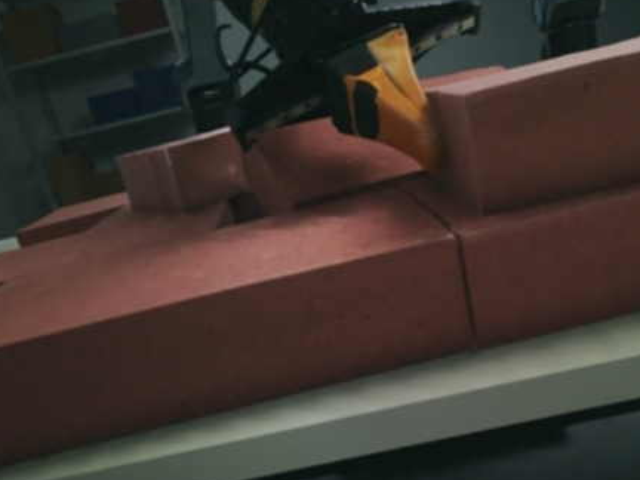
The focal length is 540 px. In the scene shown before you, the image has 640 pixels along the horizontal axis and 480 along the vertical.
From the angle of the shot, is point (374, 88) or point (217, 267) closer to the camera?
point (217, 267)

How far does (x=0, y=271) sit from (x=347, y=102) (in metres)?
0.25

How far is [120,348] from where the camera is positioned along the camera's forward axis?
0.21m

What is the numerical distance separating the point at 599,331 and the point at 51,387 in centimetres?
21.8

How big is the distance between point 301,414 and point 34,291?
16.3 cm

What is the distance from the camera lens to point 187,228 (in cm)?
34.8

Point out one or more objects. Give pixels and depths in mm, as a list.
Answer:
- red brick (597, 132): 210 mm

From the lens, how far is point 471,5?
319 mm

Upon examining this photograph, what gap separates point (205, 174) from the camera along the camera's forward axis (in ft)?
1.36

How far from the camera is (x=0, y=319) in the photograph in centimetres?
24.2

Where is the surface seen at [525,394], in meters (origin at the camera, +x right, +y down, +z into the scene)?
(0.075, 0.057, 0.195)

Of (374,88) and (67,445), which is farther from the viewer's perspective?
(374,88)

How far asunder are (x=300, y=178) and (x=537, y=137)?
15.9 centimetres

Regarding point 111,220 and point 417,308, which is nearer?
point 417,308

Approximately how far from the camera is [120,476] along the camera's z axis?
0.20 meters

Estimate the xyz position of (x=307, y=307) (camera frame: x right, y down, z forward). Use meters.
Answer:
(-0.005, 0.026, 0.210)

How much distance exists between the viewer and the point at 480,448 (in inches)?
48.70

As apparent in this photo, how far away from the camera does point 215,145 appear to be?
1.372ft
